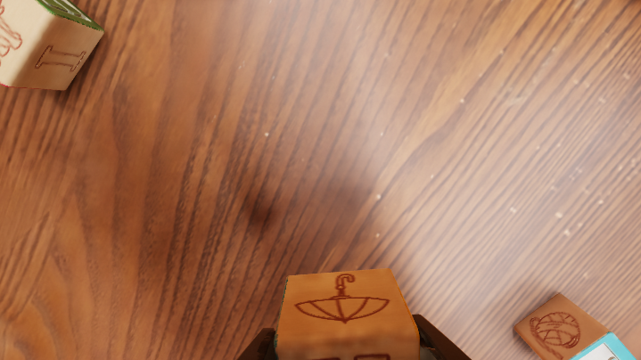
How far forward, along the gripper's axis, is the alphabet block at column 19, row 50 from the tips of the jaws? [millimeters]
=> about 41 mm
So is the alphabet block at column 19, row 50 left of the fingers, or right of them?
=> left
